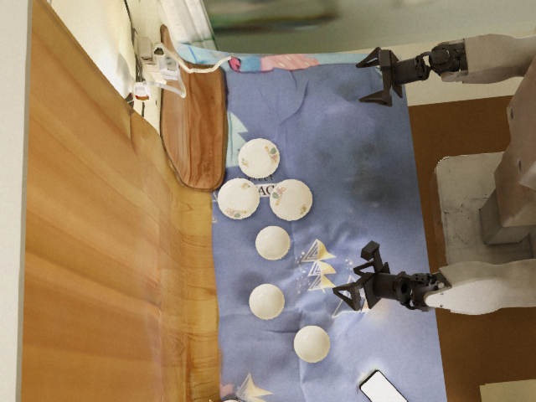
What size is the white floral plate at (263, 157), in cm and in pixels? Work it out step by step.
True size ~ 11.4 cm
Opposite edges: (237, 158), (279, 158)
Size in pixels = 279 - 237 = 42 px
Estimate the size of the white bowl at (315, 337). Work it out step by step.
True size ~ 9.2 cm
Opposite edges: (311, 324), (311, 362)
Size in pixels = 362 - 324 = 38 px
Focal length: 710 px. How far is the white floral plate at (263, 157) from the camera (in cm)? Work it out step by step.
Distance from the camera = focal length * true size / size in pixels = 710 * 11.4 / 42 = 192.7 cm
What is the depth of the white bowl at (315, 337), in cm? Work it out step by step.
Distance from the camera = focal length * true size / size in pixels = 710 * 9.2 / 38 = 171.9 cm
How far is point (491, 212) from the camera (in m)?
2.180
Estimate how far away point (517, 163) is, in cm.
154.2
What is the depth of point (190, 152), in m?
1.946
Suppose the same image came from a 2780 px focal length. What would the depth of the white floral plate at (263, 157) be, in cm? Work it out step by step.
Distance from the camera = focal length * true size / size in pixels = 2780 * 11.4 / 42 = 754.6 cm
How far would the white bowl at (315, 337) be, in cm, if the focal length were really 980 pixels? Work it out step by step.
Distance from the camera = focal length * true size / size in pixels = 980 * 9.2 / 38 = 237.3 cm
